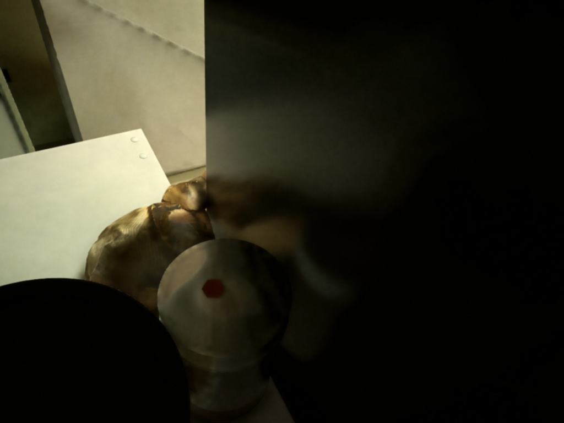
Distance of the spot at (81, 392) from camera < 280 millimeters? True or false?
True.
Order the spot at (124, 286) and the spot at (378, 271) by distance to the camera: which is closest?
The spot at (378, 271).
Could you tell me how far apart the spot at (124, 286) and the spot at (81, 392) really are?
177 millimeters.
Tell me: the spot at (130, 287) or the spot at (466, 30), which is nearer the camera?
The spot at (466, 30).
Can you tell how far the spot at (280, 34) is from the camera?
216 millimeters.
